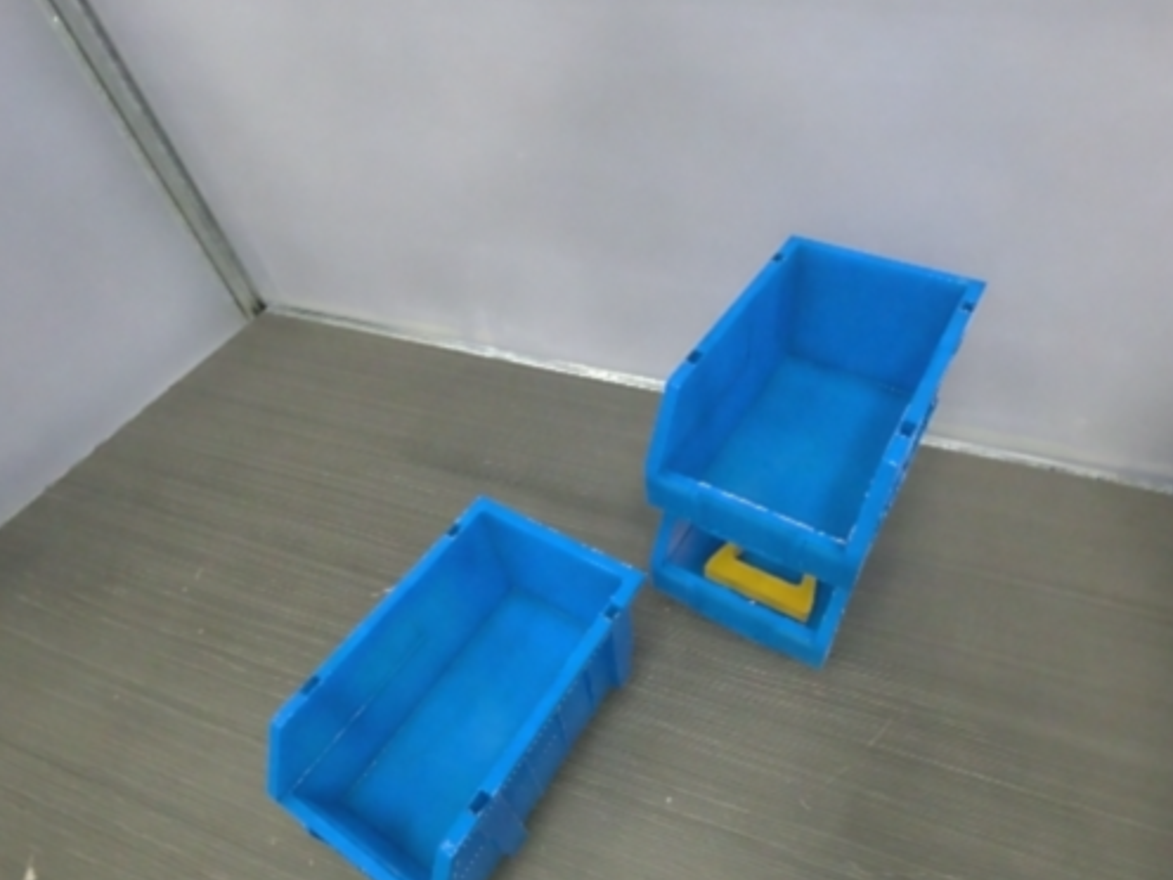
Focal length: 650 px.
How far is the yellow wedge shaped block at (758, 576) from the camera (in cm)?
54.5
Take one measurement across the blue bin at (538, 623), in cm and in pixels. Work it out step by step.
Actual size ≈ 17.3 cm
Edge pixels: (354, 629), (559, 766)
Size in pixels = √((559 - 354)² + (766 - 629)²) = 247 px
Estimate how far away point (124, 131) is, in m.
0.75
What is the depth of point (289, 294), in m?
0.92
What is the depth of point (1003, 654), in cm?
52.1
